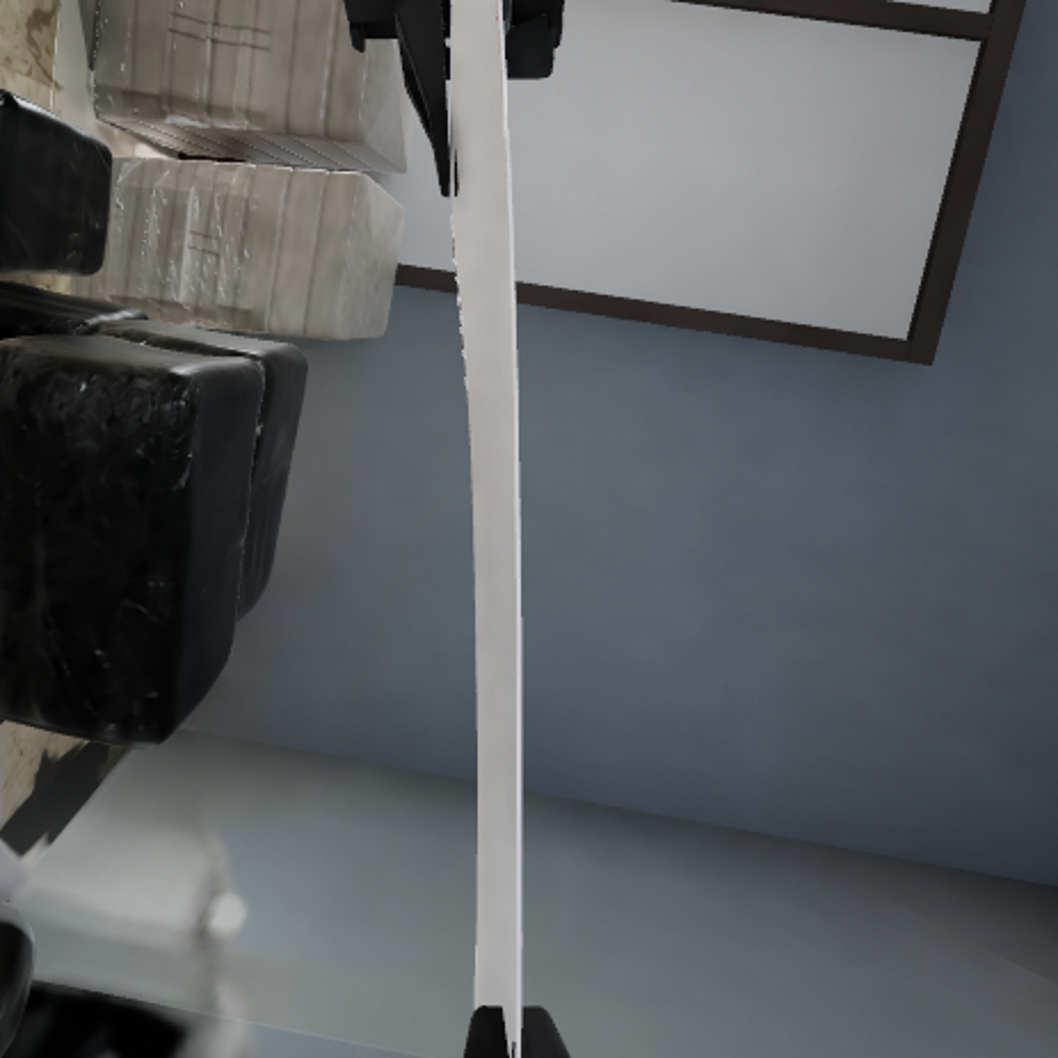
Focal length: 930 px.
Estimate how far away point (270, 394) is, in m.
1.145
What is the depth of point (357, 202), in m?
1.927
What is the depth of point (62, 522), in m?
0.848
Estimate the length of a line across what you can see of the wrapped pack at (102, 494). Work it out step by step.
Actual span ≈ 40.4 cm
Opposite edges: (73, 737), (121, 339)
Span in the image = √((121 − 73)² + (737 − 339)²) = 401 px
